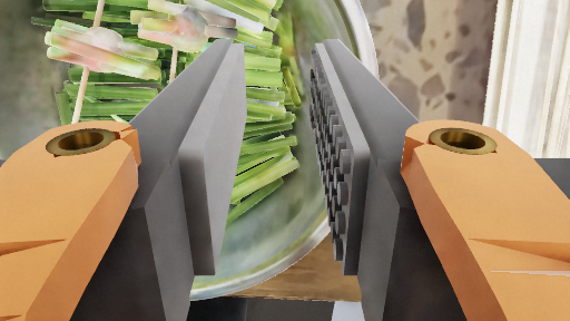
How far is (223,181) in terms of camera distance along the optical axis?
0.07 m

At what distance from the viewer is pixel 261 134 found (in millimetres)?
258

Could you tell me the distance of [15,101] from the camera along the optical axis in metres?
0.23

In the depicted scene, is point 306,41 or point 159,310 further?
point 306,41

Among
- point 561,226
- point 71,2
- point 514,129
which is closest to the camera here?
point 561,226

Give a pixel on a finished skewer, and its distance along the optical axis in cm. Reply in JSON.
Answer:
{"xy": [100, 56], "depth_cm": 20.5}

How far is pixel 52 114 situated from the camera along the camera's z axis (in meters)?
0.25

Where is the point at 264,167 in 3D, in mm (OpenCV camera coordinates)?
(-13, 5, 258)

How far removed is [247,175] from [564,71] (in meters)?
0.20

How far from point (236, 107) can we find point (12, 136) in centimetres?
20.9

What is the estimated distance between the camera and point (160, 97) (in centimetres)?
6.3

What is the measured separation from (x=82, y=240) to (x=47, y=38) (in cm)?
21.3

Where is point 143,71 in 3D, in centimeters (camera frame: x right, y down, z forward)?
(-7.7, -4.8, 22.1)

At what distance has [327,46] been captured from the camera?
0.10 meters

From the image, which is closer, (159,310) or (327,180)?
(159,310)

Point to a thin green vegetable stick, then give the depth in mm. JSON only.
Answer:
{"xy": [255, 61], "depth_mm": 229}

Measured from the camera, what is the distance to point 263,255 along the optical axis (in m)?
0.24

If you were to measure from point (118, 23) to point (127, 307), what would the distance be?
0.22 metres

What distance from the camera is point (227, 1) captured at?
0.23 m
